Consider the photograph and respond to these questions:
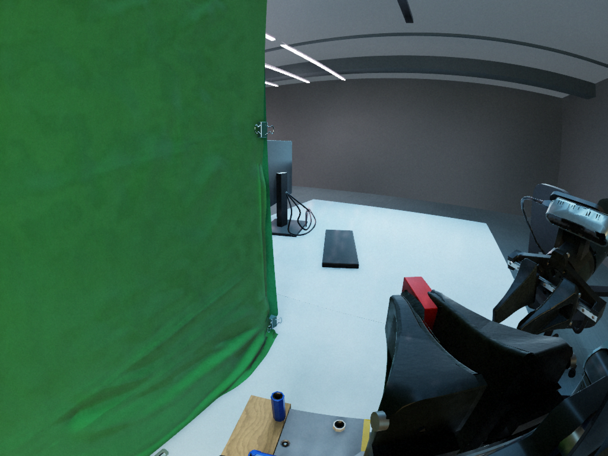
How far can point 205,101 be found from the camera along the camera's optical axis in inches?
15.06

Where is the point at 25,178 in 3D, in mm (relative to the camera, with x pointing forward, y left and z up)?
(177, 285, 51)

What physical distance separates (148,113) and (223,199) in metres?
0.200

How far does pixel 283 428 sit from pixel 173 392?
23.2 centimetres

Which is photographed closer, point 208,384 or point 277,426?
point 277,426

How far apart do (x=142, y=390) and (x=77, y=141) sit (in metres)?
0.360

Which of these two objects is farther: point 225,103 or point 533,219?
point 533,219

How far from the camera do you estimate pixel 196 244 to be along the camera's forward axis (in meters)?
0.421

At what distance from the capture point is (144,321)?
0.338 m

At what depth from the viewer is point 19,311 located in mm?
176

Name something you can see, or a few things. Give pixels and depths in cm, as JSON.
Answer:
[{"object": "black rectangular slab", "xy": [333, 252], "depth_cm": 112.6}]

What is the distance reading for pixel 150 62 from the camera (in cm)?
28.0

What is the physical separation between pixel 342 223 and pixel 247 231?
1.121 metres

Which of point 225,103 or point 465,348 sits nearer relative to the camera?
point 465,348

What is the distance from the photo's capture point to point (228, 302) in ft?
1.684

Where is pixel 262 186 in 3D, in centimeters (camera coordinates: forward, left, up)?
(55.0, 8.3, 8.3)

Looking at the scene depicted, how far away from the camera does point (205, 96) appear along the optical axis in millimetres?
379

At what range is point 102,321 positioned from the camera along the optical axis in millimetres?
277
